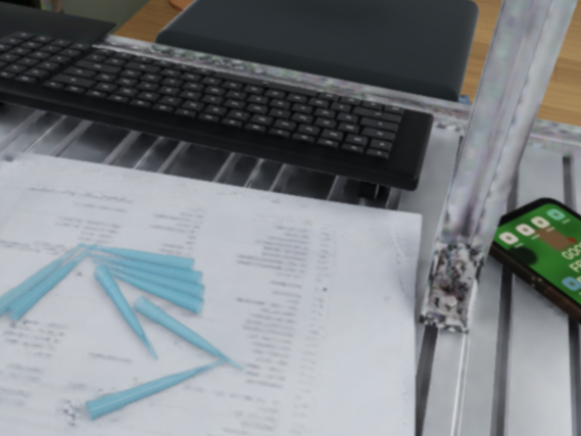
Less than 0.74 m between the lens and the spot at [479, 243]? -> yes
farther from camera: the spot at [386, 396] or the spot at [557, 227]? -> The spot at [557, 227] is the more distant one.
I'm wondering how far the spot at [557, 227] is from the spot at [260, 94]. -> Just about 0.236 m.
What depth does the camera see the spot at [8, 197] at? -> Its depth is about 0.462 m.
What's the range from the camera to the spot at [68, 120]? -> Maybe 0.545 m.
Of the spot at [260, 94] and the spot at [252, 248], which sits deeper in the scene? -> The spot at [260, 94] is more distant.
dist the spot at [252, 248] to the spot at [386, 396]? -> Around 0.129 m.
